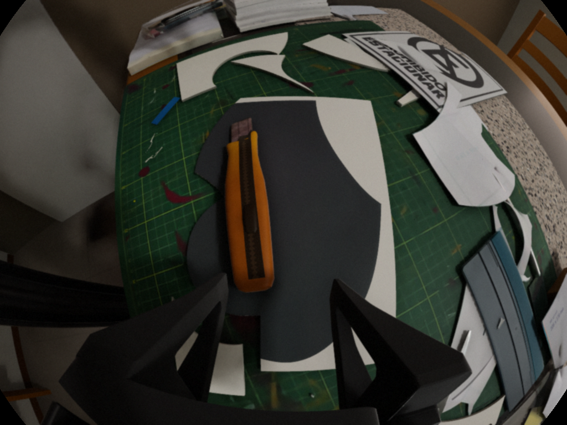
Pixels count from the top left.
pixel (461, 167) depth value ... 180mm
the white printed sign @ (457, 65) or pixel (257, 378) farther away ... the white printed sign @ (457, 65)
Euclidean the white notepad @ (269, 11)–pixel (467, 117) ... 336mm
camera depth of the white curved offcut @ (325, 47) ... 253mm
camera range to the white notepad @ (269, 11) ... 277mm
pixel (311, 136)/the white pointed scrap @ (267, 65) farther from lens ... the white pointed scrap @ (267, 65)
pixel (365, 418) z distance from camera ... 28mm
